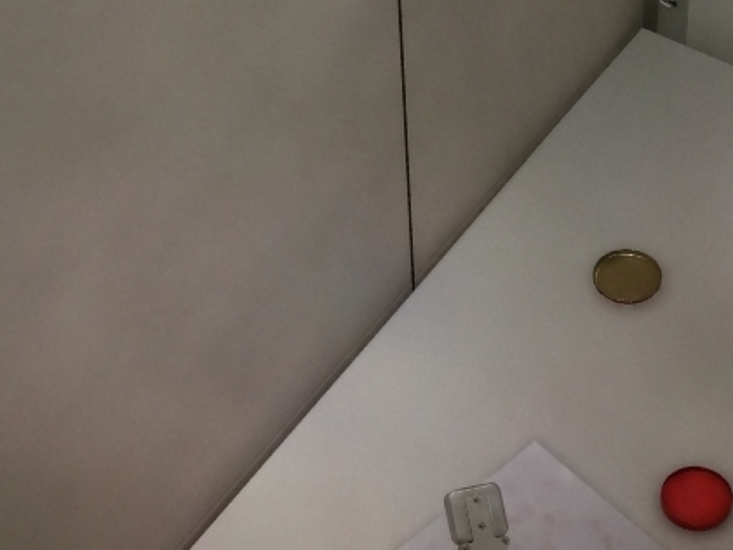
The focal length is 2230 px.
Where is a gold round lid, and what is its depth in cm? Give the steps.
Position in the image: (629, 281)
Edges: (591, 276), (661, 276)
Size in pixels = 661 − 591 = 70 px
True size ≈ 6.6 cm
Depth = focal length × true size ÷ size in pixels = 2230 × 6.6 ÷ 70 = 210.3 cm
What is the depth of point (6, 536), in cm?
167.4
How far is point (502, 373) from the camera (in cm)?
205.6
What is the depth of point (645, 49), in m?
2.344
